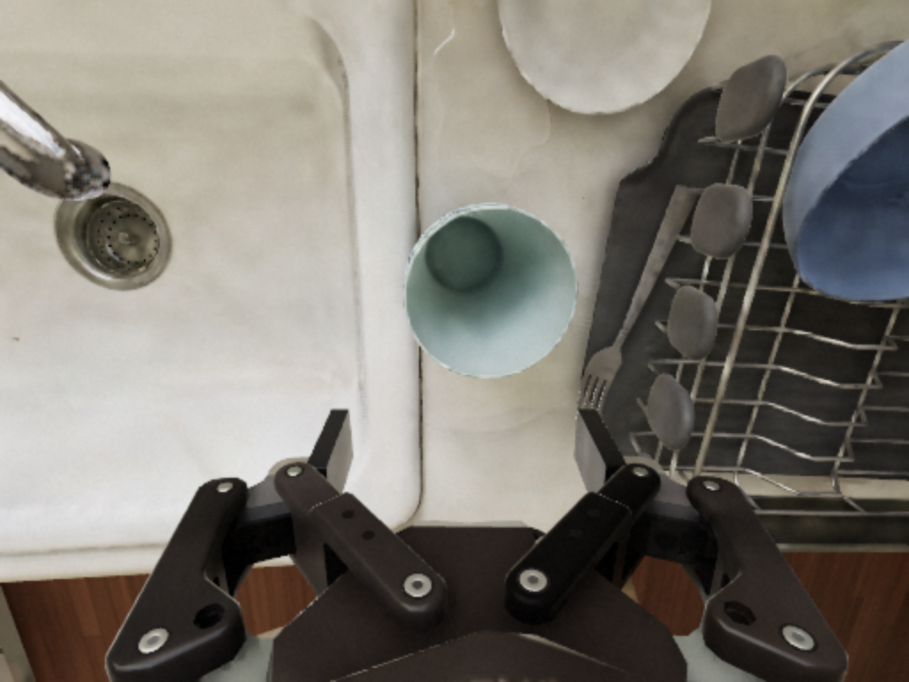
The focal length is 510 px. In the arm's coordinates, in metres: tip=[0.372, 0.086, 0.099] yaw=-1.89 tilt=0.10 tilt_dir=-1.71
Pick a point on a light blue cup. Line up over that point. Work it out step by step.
Light blue cup: pixel (505, 309)
Where the gripper would land: (446, 345)
Gap right in the image: about 0.042 m
Gap up in the image: about 0.007 m
Image right, in the arm's axes = (cos(yaw), sin(yaw)) = (cos(-1.89), sin(-1.89)) = (-0.314, -0.949)
Image up, in the arm's axes = (-sin(yaw), cos(yaw)) = (0.949, -0.314)
Move = gap right * image right + gap up * image up = 0.042 * (-0.314, -0.949) + 0.007 * (0.949, -0.314) = (-0.007, -0.042) m
Goal = tip + move = (0.372, 0.086) + (-0.007, -0.042) = (0.365, 0.044) m
Distance to move = sqrt((-0.007)^2 + (-0.042)^2) = 0.043 m
Lined up before the move (within 0.02 m)? 0.043 >= 0.02, so no
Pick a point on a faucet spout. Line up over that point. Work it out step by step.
Faucet spout: pixel (34, 139)
Where the gripper would land: (446, 345)
Gap right in the image: about -0.161 m
Gap up in the image: about 0.106 m
Image right, in the arm's axes = (cos(yaw), sin(yaw)) = (cos(-1.89), sin(-1.89)) = (-0.314, -0.949)
Image up, in the arm's axes = (-sin(yaw), cos(yaw)) = (0.949, -0.314)
Move = gap right * image right + gap up * image up = -0.161 * (-0.314, -0.949) + 0.106 * (0.949, -0.314) = (0.151, 0.120) m
Goal = tip + move = (0.372, 0.086) + (0.151, 0.120) = (0.523, 0.206) m
Distance to move = sqrt(0.151^2 + 0.120^2) = 0.193 m
Lined up before the move (within 0.02 m)? 0.193 >= 0.02, so no
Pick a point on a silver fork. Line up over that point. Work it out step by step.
Silver fork: pixel (609, 361)
Where the gripper would land: (446, 345)
Gap right in the image: about 0.138 m
Gap up in the image: about -0.052 m
Image right, in the arm's axes = (cos(yaw), sin(yaw)) = (cos(-1.89), sin(-1.89)) = (-0.314, -0.949)
Image up, in the arm's axes = (-sin(yaw), cos(yaw)) = (0.949, -0.314)
Move = gap right * image right + gap up * image up = 0.138 * (-0.314, -0.949) + (-0.052) * (0.949, -0.314) = (-0.093, -0.115) m
Goal = tip + move = (0.372, 0.086) + (-0.093, -0.115) = (0.279, -0.029) m
Distance to move = sqrt((-0.093)^2 + (-0.115)^2) = 0.148 m
Lined up before the move (within 0.02 m)? 0.148 >= 0.02, so no
